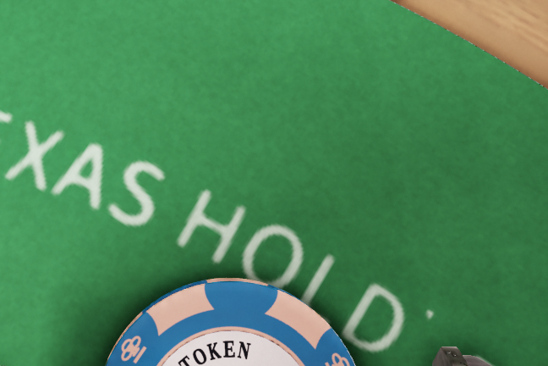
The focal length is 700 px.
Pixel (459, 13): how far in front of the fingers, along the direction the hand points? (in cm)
4.9 centimeters

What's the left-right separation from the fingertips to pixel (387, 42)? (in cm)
Right: 2.7 centimeters

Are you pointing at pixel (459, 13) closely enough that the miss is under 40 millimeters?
No

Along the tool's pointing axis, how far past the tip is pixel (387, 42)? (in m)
0.043 meters

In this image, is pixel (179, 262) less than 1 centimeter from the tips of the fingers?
No

